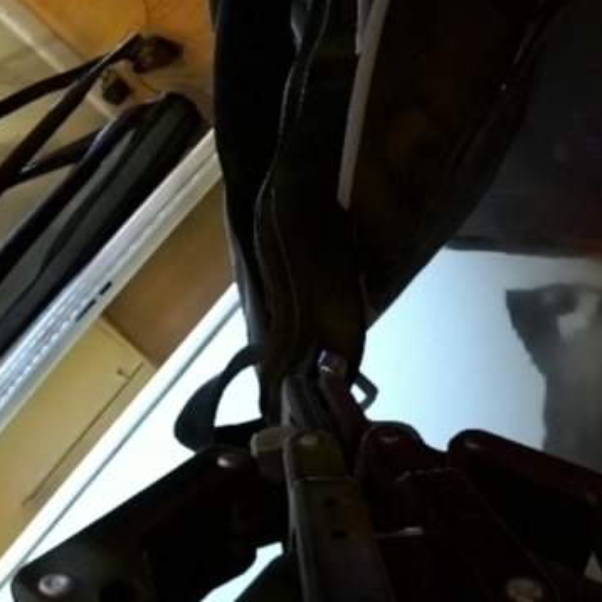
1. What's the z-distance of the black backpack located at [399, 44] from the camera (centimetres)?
14.1
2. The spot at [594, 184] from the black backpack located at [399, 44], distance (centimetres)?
41.0
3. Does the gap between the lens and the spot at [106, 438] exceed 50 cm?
yes
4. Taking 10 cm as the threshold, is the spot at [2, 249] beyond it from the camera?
no
